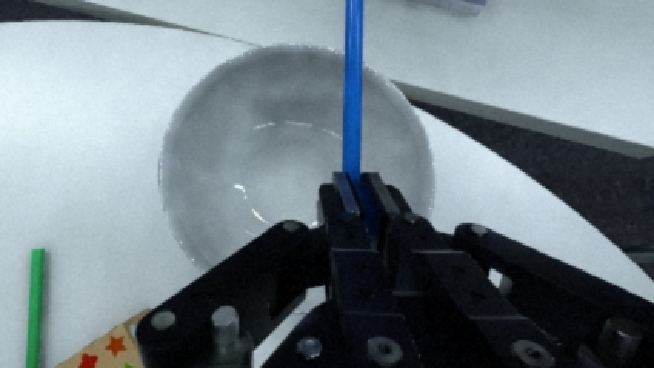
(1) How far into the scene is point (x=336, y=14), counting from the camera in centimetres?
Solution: 32.3
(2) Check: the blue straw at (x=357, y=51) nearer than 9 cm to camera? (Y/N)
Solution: N
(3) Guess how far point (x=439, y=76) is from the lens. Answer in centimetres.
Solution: 32.6
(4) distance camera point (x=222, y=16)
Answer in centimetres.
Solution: 30.8
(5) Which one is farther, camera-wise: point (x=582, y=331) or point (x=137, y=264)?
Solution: point (x=137, y=264)
